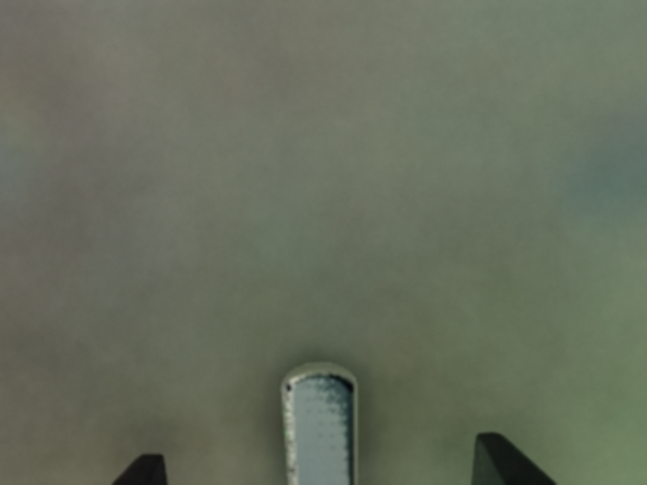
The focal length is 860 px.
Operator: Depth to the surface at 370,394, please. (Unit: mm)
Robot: about 115 mm
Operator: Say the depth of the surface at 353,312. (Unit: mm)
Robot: about 106 mm
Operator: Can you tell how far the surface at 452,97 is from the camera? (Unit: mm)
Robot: about 87 mm
